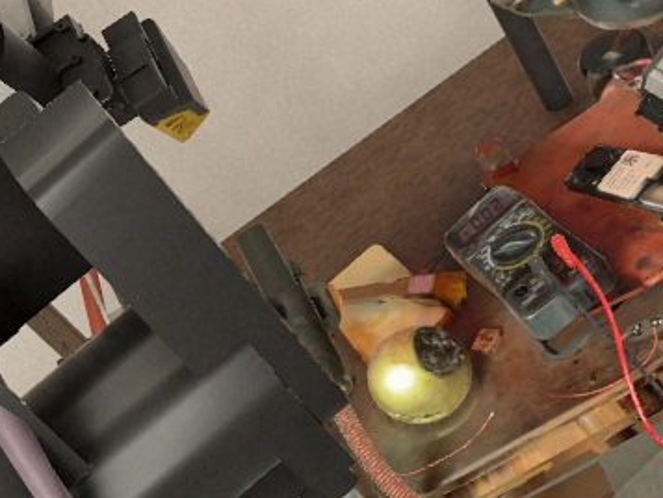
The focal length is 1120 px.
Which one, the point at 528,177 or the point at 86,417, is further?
the point at 528,177

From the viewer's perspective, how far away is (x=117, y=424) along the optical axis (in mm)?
293

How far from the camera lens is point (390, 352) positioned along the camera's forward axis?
30.70 inches

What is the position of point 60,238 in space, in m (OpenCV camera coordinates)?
(-0.073, -0.003, 0.301)

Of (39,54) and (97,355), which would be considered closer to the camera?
(97,355)

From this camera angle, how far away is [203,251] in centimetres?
27.6

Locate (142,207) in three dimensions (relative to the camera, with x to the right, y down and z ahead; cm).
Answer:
(-4.5, -1.0, 26.6)

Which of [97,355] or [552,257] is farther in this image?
[552,257]

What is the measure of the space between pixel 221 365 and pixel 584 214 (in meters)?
0.57

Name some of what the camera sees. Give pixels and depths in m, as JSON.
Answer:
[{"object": "gold tip cleaner ball", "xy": [411, 365], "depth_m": 0.765}, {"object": "black circuit board", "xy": [634, 168], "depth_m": 0.814}]

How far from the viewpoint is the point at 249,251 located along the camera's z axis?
790 millimetres

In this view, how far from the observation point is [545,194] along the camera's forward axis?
860 mm

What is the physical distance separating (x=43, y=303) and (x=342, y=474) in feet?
0.33

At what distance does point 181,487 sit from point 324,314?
1.637 feet

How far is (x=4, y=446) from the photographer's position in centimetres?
27.2

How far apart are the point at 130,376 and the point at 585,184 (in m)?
0.59

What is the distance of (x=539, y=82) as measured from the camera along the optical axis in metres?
0.94

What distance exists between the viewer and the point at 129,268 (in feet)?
0.89
